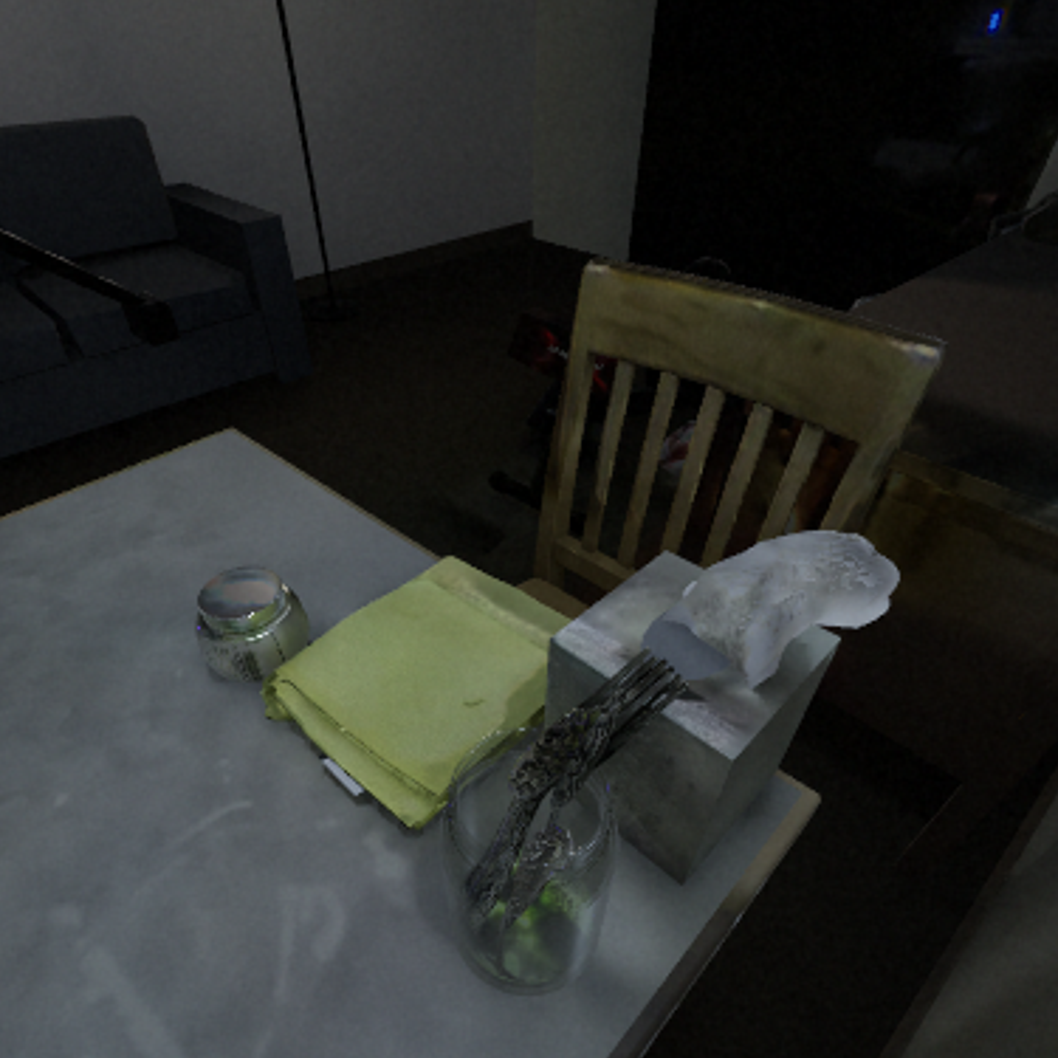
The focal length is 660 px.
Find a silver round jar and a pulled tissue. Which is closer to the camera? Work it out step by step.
Silver round jar: pixel (260, 658), depth ≈ 48.9 cm
Pulled tissue: pixel (797, 585), depth ≈ 30.3 cm
Depths: 30.3 < 48.9
Closer to the camera: pulled tissue
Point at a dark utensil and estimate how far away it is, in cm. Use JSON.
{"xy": [605, 726], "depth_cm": 27.0}
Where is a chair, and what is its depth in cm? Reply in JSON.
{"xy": [630, 325], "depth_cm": 80.9}
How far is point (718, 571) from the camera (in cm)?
33.7
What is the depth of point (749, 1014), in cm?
100.6
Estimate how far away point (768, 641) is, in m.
0.321
